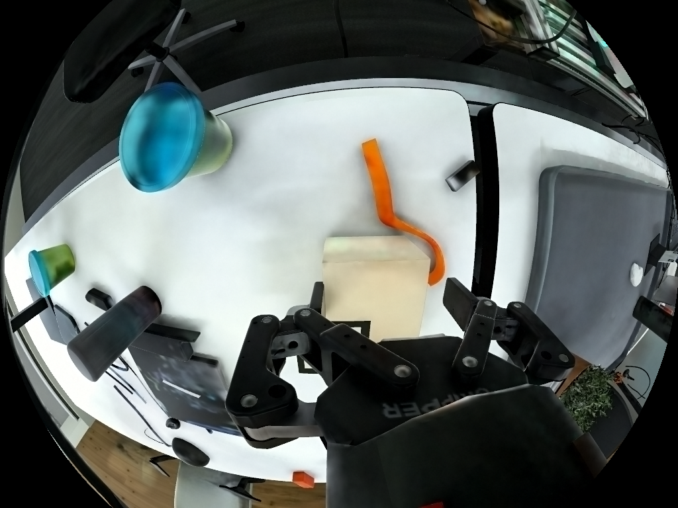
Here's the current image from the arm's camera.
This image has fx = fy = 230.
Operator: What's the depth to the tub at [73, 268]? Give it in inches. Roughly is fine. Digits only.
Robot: 8
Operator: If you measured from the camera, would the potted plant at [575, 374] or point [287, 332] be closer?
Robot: point [287, 332]
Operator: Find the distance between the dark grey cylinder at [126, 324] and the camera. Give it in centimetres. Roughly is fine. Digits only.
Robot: 16
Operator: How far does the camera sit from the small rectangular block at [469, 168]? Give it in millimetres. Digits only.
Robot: 173
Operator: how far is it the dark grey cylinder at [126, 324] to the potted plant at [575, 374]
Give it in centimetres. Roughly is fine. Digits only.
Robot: 56
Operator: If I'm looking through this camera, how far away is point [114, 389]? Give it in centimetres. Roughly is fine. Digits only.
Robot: 30
